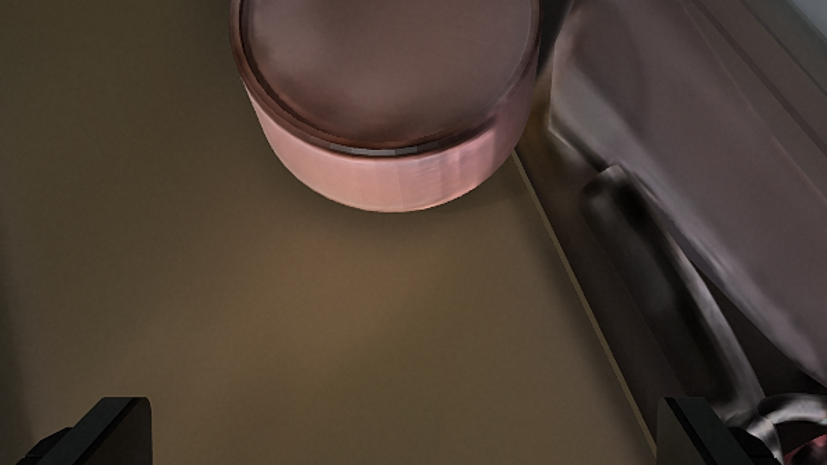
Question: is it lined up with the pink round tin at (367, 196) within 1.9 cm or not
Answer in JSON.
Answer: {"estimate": false}

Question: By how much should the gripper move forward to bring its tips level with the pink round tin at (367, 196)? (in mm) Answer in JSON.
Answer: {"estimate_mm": 100}

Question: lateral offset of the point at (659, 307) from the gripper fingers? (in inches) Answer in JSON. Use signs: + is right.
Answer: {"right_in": 2.7}

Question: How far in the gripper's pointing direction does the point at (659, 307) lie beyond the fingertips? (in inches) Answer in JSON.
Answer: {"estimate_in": 3.9}

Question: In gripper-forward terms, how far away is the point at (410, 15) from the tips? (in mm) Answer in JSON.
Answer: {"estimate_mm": 98}

